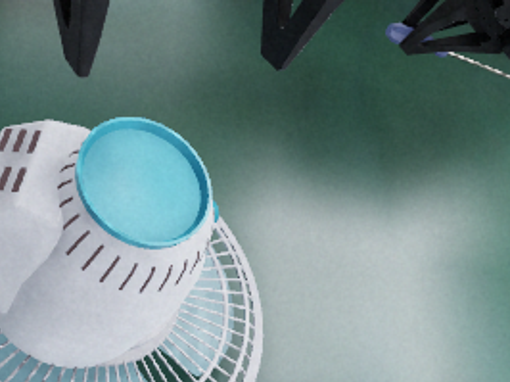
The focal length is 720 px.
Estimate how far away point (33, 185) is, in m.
0.297
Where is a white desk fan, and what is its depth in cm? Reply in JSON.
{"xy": [73, 306], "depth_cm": 31.4}
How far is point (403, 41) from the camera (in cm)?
59.1
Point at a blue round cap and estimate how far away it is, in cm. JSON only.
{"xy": [121, 192], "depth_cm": 29.3}
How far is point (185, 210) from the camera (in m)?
0.304
